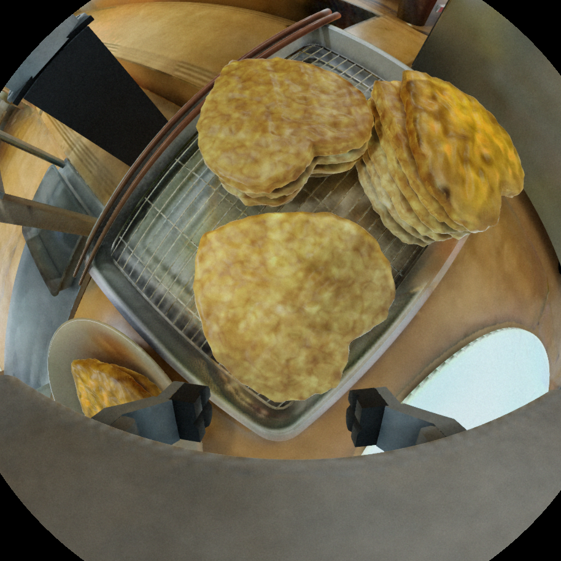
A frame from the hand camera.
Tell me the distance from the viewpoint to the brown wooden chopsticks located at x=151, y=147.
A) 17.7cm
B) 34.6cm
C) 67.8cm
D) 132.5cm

A

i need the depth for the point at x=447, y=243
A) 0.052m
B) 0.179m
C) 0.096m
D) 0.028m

B

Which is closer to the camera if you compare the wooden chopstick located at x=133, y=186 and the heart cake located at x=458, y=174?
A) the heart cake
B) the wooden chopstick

A

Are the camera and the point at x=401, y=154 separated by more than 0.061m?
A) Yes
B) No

A

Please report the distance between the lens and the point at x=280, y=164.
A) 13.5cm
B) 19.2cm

A

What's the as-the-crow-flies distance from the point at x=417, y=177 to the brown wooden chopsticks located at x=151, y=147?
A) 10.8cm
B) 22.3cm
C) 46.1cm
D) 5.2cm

B

